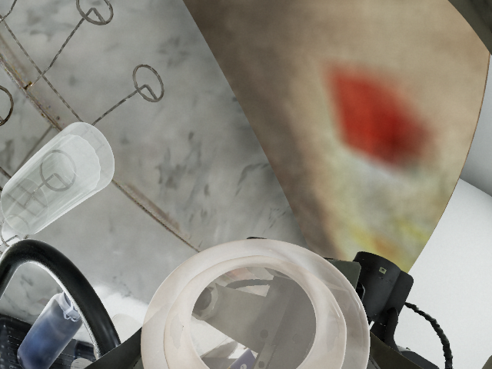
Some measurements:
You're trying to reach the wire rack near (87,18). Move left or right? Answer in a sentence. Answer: The wire rack near (87,18) is positioned to the gripper's left.
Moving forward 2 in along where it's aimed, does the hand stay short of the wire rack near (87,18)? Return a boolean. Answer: True
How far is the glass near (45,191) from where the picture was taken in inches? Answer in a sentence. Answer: The glass near (45,191) is at a depth of 5.1 in.
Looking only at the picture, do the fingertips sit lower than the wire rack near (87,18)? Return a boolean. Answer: True.
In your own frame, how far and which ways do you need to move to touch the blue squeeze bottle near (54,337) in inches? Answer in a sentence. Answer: The hand-frame displacement from the fingertips to the blue squeeze bottle near (54,337) is 10.1 in left, 6.8 in down and 1.3 in forward.
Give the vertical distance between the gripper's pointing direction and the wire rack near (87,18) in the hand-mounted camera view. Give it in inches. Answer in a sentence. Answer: The TCP, moving up or down in the tool frame to center on the wire rack near (87,18), needs to go 6.1 in up.
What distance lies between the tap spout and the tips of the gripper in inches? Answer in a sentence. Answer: The separation between the fingertips and the tap spout measures 4.8 in.
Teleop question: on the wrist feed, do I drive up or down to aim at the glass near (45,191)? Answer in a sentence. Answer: In this camera frame, the fingers aim at the glass near (45,191) once they move up.
